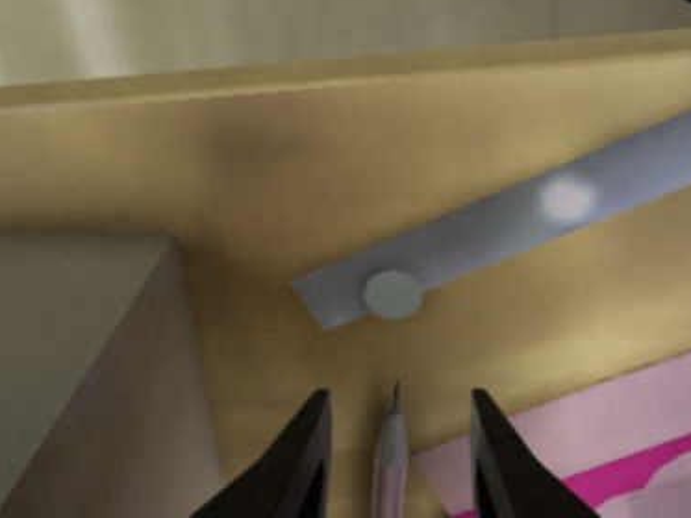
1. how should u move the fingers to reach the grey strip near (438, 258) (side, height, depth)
Right 0.010 m, then up 0.019 m, then forward 0.036 m
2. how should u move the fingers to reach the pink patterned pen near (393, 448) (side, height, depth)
Left 0.003 m, then down 0.045 m, then forward 0.029 m
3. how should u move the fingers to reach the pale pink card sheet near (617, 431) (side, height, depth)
Right 0.067 m, then down 0.046 m, then forward 0.037 m
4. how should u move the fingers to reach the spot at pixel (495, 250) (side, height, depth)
Right 0.025 m, then up 0.021 m, then forward 0.036 m
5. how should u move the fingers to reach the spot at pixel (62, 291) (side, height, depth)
Left 0.076 m, then up 0.026 m, then forward 0.010 m
